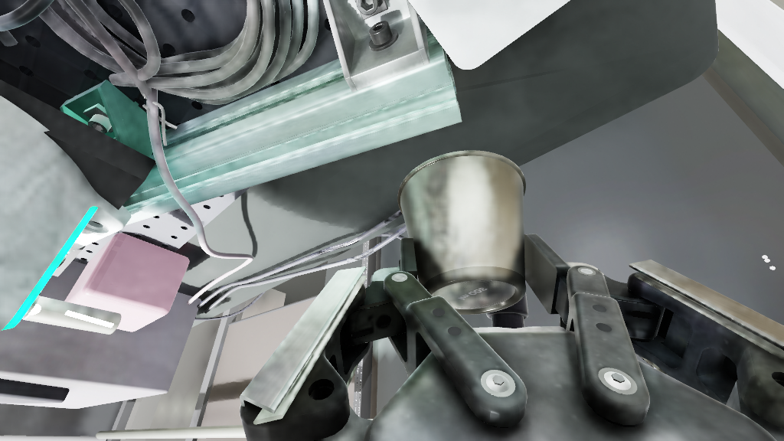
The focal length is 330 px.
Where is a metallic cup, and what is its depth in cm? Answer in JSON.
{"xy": [465, 260], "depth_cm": 13.9}
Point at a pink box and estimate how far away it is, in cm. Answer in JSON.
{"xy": [132, 280], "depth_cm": 32.0}
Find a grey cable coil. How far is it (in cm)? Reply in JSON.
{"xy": [241, 61], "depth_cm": 16.7}
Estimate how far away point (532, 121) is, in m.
0.232
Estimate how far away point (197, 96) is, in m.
0.185
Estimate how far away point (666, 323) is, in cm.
11.6
